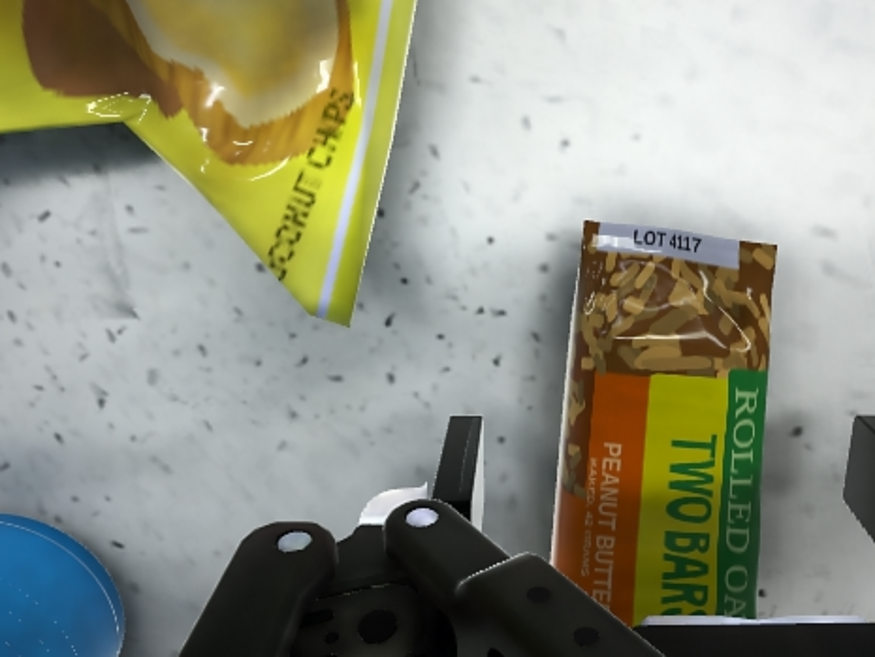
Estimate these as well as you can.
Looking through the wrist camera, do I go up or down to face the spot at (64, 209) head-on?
up
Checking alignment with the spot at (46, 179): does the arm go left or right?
left
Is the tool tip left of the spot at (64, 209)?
no
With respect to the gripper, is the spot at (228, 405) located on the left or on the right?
left
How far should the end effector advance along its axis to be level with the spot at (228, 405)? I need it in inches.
0.2
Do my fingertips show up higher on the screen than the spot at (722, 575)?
yes
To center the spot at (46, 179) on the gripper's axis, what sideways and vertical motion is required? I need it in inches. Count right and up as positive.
(-5.2, 2.2)
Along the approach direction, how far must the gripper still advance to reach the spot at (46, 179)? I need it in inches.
0.3
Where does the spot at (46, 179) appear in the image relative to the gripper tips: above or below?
above
